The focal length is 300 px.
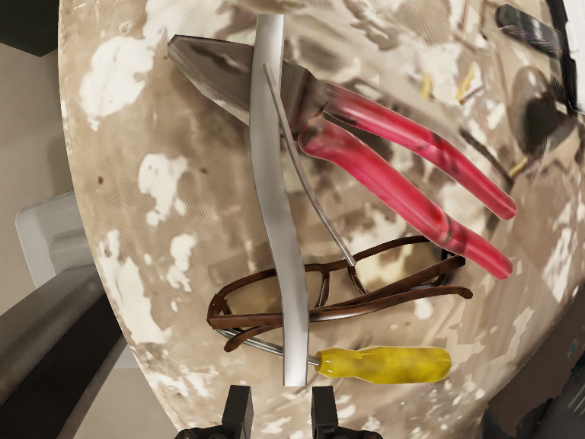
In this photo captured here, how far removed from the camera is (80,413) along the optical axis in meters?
0.292

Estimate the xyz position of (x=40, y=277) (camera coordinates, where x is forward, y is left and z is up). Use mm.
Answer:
(559, 650, -150)

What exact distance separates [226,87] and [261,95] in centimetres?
1.5

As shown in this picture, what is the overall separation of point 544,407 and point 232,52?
1.073 feet

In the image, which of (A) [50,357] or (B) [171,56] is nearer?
(B) [171,56]

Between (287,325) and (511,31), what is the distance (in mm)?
231

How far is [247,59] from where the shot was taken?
11.5 cm

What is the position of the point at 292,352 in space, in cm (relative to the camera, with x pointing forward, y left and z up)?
(12.8, 0.0, -6.1)

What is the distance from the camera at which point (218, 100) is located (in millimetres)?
115

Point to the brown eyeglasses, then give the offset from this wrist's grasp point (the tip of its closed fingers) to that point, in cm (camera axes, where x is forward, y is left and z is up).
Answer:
(386, 264), offset (5.2, -5.6, 4.8)

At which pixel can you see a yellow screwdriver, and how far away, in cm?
(359, 364), 14.8 cm

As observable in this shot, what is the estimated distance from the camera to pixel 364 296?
0.131 meters

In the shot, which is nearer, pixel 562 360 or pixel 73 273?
pixel 562 360

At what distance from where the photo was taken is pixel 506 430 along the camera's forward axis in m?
0.152

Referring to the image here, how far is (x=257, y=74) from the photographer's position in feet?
0.353

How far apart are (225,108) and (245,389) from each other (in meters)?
0.113

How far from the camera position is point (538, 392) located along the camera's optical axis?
159 mm

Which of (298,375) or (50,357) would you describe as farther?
(50,357)

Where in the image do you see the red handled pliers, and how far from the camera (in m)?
[324,140], 0.113 m

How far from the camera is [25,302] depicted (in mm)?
351
